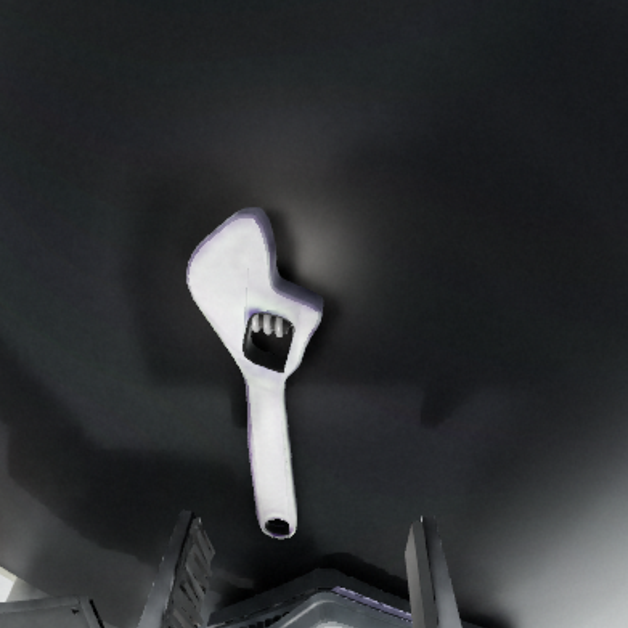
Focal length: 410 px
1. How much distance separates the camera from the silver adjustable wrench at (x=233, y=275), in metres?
Maybe 0.117 m.
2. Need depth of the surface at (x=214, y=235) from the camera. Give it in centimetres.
11.1 cm.
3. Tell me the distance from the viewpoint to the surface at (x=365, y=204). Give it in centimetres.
11.5 cm or so.
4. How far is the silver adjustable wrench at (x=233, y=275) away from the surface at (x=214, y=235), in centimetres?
Roughly 1.3 cm.
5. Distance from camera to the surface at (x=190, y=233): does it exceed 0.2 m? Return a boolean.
false
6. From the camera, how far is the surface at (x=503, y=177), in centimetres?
10.8 cm from the camera.
